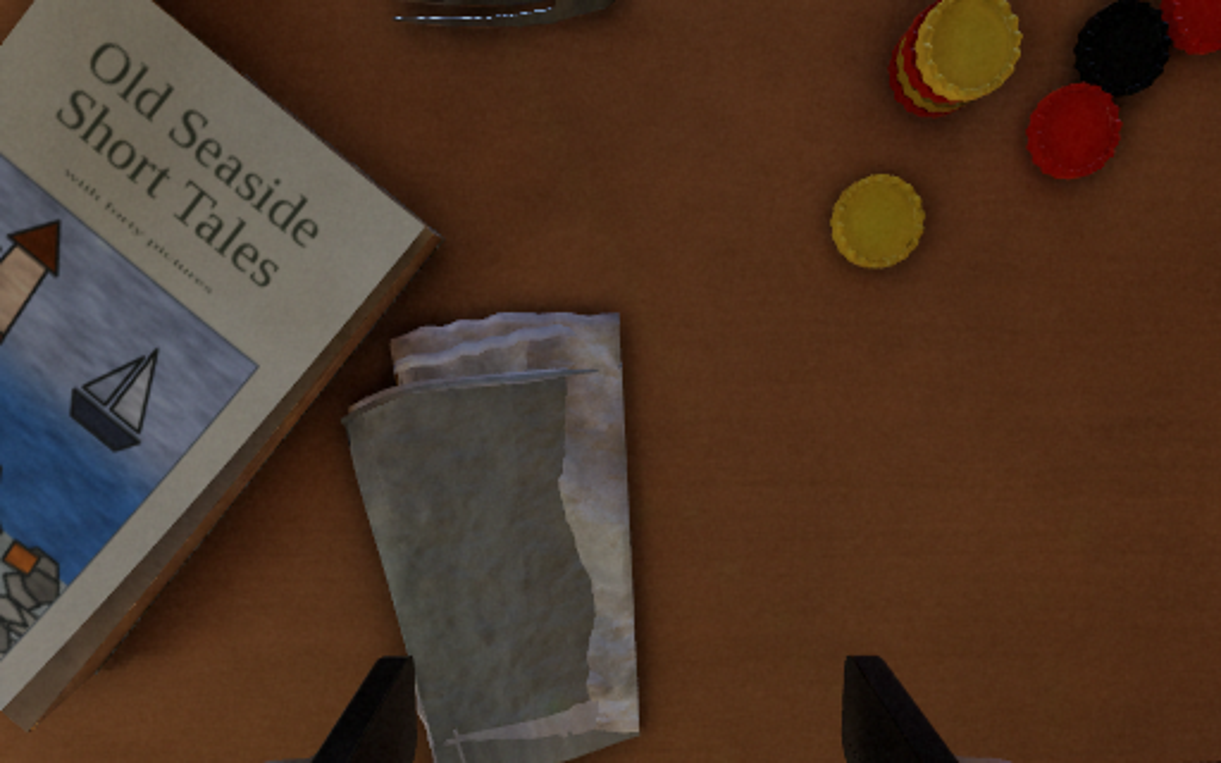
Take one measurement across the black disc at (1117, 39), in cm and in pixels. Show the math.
Real size ≈ 3.2 cm
Edges: (1102, 8), (1142, 90)
Apparent size = √((1142 - 1102)² + (90 - 8)²) = 91 px
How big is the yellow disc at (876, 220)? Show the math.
Real size ≈ 3.2 cm
Edges: (869, 266), (885, 174)
Apparent size = √((885 - 869)² + (266 - 174)²) = 93 px
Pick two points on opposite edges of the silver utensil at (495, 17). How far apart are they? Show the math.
Real size ≈ 5.8 cm
Edges: (426, 25), (607, 6)
Apparent size = √((607 - 426)² + (25 - 6)²) = 182 px
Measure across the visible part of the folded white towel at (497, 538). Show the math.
Real size ≈ 8.7 cm
Edges: (376, 545), (629, 532)
Apparent size = √((629 - 376)² + (545 - 532)²) = 253 px
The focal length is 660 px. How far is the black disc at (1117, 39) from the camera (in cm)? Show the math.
Distance = focal length · real size / apparent size = 660 · 3.2 / 91 = 23.2 cm
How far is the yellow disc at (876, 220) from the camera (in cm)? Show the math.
Distance = focal length · real size / apparent size = 660 · 3.2 / 93 = 22.7 cm
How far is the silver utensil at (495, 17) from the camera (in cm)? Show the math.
Distance = focal length · real size / apparent size = 660 · 5.8 / 182 = 21.0 cm
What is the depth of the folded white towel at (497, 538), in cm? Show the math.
Distance = focal length · real size / apparent size = 660 · 8.7 / 253 = 22.7 cm
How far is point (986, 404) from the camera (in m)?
0.250
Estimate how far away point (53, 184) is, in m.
0.185
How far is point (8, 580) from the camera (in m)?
0.184
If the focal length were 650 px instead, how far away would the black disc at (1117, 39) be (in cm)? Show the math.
Distance = focal length · real size / apparent size = 650 · 3.2 / 91 = 22.9 cm
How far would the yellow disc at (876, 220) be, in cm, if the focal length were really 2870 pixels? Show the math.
Distance = focal length · real size / apparent size = 2870 · 3.2 / 93 = 98.8 cm
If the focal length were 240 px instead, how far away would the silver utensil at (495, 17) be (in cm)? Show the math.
Distance = focal length · real size / apparent size = 240 · 5.8 / 182 = 7.6 cm
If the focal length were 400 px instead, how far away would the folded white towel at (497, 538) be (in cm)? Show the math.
Distance = focal length · real size / apparent size = 400 · 8.7 / 253 = 13.8 cm
